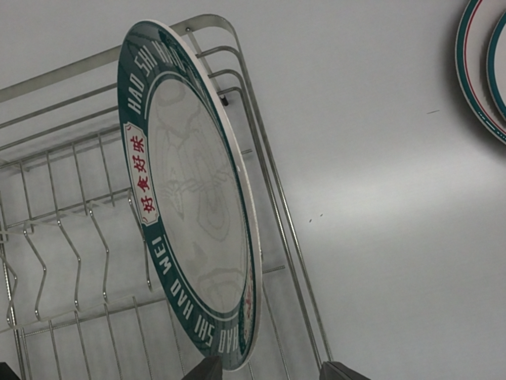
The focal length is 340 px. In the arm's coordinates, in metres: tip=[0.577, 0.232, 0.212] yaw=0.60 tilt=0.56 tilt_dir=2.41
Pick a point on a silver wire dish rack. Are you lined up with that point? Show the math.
Silver wire dish rack: pixel (15, 328)
Going straight down, the gripper lands at: (292, 272)
Gap right in the picture: about -0.211 m
Gap up in the picture: about -0.034 m
Picture right, in the arm's axes = (cos(yaw), sin(yaw)) = (cos(0.60), sin(0.60)) = (0.825, 0.565)
Picture up, in the arm's axes = (-sin(yaw), cos(yaw)) = (-0.565, 0.825)
Move = gap right * picture right + gap up * picture up = -0.211 * (0.825, 0.565) + (-0.034) * (-0.565, 0.825) = (-0.155, -0.147) m
New position = tip + move = (0.577, 0.232) + (-0.155, -0.147) = (0.422, 0.085) m
Length of the move = sqrt((-0.155)^2 + (-0.147)^2) = 0.214 m
Lined up (within 0.02 m)? 0.214 >= 0.02, so no
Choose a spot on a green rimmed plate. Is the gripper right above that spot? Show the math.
Green rimmed plate: pixel (185, 152)
Going straight down, the gripper lands at: (292, 272)
Gap right in the picture: about -0.052 m
Gap up in the picture: about 0.087 m
Picture right, in the arm's axes = (cos(yaw), sin(yaw)) = (cos(0.60), sin(0.60)) = (0.825, 0.565)
Picture up, in the arm's axes = (-sin(yaw), cos(yaw)) = (-0.565, 0.825)
Move = gap right * picture right + gap up * picture up = -0.052 * (0.825, 0.565) + 0.087 * (-0.565, 0.825) = (-0.092, 0.042) m
New position = tip + move = (0.577, 0.232) + (-0.092, 0.042) = (0.485, 0.274) m
Length of the move = sqrt((-0.092)^2 + 0.042^2) = 0.101 m
Lined up (within 0.02 m)? 0.101 >= 0.02, so no
